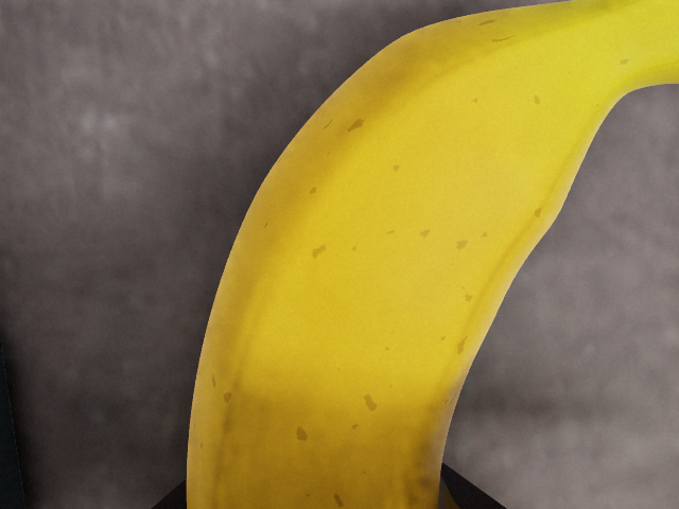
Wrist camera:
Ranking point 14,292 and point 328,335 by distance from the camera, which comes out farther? point 14,292
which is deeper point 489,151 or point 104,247 point 104,247
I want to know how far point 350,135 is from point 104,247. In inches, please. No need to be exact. 3
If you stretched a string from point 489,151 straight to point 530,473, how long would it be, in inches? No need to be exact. 3
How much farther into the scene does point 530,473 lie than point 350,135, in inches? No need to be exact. 2
